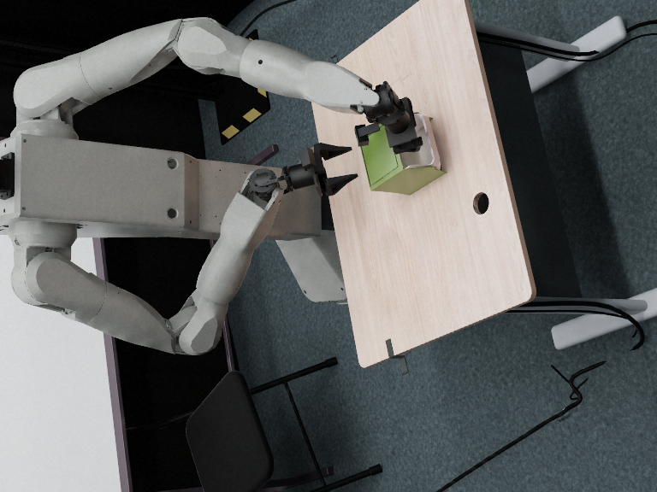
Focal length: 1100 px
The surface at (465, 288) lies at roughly 2.50 m from the camera.
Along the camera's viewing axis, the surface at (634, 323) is 2.75 m out.
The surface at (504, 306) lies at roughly 2.40 m from the camera.
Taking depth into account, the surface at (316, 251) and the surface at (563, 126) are 0.79 m apart.
